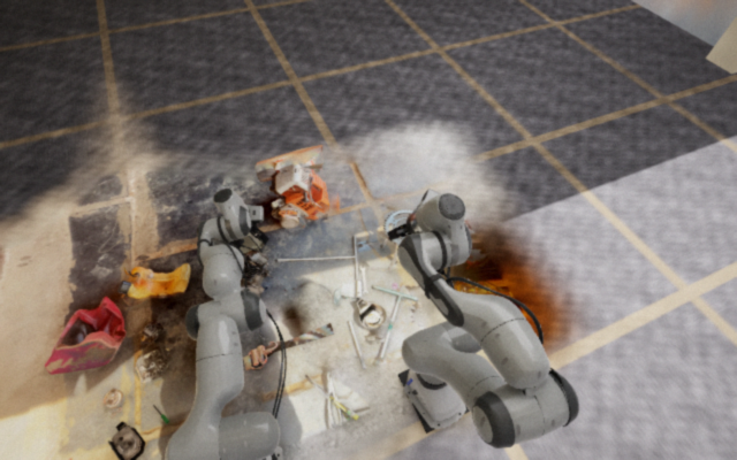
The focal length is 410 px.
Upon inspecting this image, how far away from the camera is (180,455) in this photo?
2.956ft

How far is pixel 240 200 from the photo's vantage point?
1453 millimetres

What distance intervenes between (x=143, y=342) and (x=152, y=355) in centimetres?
8.9

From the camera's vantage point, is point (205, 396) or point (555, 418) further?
point (205, 396)

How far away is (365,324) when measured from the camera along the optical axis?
1.498 meters

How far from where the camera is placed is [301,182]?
1614mm

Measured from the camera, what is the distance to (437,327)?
1113 millimetres

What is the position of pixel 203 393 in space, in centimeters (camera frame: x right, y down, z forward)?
(-38.8, 38.5, 95.6)

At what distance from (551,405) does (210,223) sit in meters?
1.145

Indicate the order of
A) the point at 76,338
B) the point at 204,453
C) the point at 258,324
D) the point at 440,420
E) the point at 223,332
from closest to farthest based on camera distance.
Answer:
the point at 204,453 → the point at 223,332 → the point at 258,324 → the point at 440,420 → the point at 76,338

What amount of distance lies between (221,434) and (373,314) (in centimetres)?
70.4

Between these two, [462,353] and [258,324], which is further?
[258,324]

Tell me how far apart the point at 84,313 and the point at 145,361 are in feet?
0.980

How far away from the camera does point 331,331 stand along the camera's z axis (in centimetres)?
149.0

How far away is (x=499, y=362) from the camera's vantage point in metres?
0.793

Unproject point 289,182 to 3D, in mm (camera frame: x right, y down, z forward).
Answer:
(-311, -189, 1607)

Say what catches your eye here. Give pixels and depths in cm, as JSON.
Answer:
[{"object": "red engine cover", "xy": [89, 345], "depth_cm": 131.9}, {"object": "brown strap", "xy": [263, 355], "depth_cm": 140.8}, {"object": "orange fuel tank", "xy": [161, 285], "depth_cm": 155.0}]

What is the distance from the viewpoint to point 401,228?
1213mm
